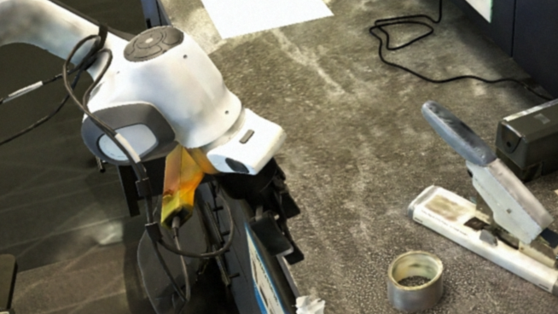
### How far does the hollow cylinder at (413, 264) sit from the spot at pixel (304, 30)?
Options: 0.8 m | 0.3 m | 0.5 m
0.8 m

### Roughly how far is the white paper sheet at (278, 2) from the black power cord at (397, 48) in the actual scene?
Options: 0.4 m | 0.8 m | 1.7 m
0.4 m

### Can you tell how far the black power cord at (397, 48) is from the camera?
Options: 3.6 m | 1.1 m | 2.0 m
2.0 m

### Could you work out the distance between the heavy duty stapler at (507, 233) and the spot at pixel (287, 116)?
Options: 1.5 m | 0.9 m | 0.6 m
0.6 m

